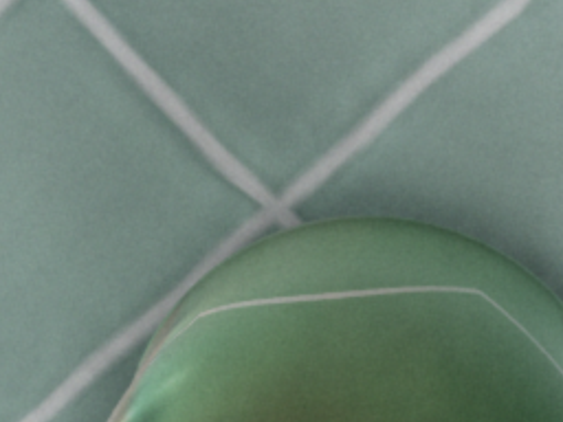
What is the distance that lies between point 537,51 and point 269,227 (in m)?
0.037

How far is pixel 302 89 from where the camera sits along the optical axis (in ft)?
0.465

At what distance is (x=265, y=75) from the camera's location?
0.466 ft

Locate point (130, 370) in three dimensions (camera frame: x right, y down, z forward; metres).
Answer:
(-0.018, 0.019, 0.150)

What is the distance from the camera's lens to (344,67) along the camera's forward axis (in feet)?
0.462

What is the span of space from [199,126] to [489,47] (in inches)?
1.37

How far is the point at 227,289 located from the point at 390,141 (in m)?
0.028

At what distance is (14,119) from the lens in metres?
0.146

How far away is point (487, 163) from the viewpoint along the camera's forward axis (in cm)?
14.0

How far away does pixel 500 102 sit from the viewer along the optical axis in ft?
0.456

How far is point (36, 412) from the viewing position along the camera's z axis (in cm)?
15.2

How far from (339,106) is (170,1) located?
23 mm

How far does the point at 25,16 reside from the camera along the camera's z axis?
0.144 meters

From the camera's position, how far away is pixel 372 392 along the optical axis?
0.302 ft

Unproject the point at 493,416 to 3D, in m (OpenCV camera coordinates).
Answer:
(0.016, 0.016, 0.093)

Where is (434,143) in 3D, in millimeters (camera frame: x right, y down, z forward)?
(18, -8, 141)
